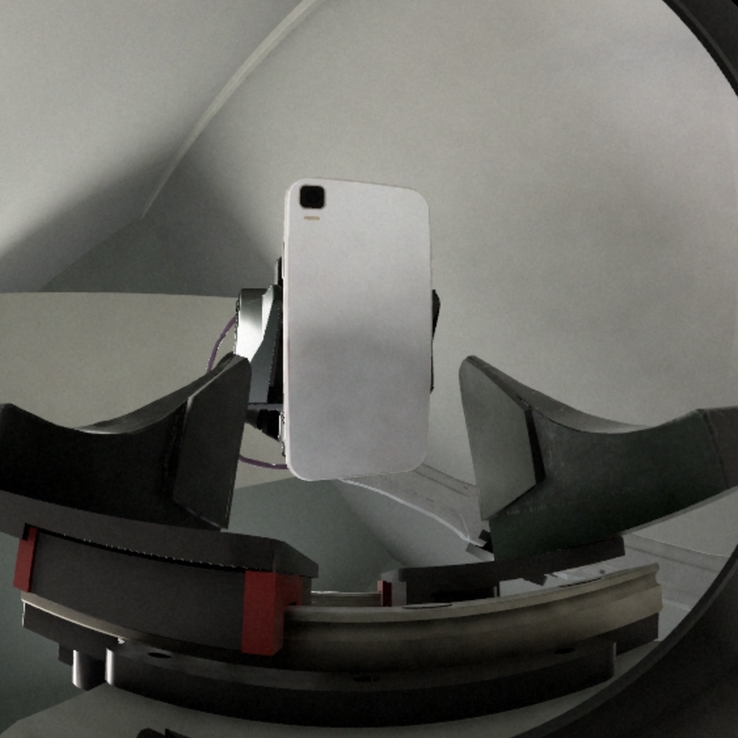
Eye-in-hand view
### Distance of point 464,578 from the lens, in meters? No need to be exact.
From the lens, point 464,578 is about 0.07 m away.

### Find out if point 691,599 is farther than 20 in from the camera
no

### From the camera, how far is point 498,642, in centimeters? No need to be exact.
The depth of point 498,642 is 3 cm.

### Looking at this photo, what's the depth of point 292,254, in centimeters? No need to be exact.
Point 292,254 has a depth from the camera of 17 cm.

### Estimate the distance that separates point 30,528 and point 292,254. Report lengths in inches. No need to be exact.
Point 30,528 and point 292,254 sit about 6 in from each other.

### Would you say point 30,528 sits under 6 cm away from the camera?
yes

